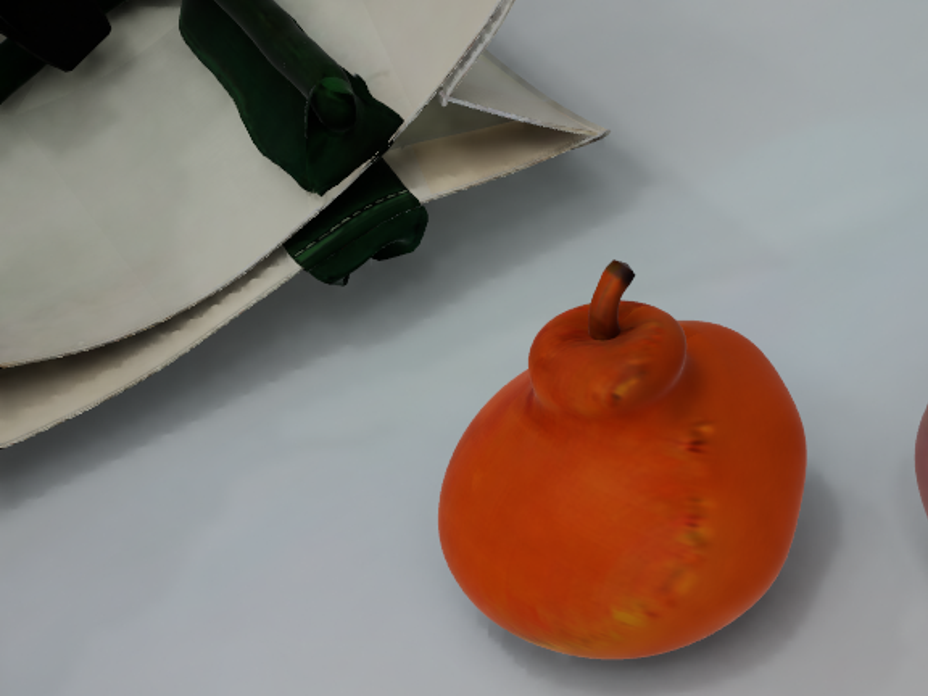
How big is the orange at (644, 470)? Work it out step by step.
Actual size ≈ 8.9 cm
Opposite edges: (519, 637), (745, 338)
Size in pixels = √((745 − 519)² + (637 − 338)²) = 375 px
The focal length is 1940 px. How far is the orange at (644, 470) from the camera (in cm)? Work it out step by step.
Depth = focal length × actual size / size in pixels = 1940 × 8.9 / 375 = 46.0 cm
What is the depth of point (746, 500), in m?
0.441
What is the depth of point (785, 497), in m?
0.450
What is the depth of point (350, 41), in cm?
58.5
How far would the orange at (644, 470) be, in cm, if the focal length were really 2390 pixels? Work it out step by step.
Depth = focal length × actual size / size in pixels = 2390 × 8.9 / 375 = 56.7 cm
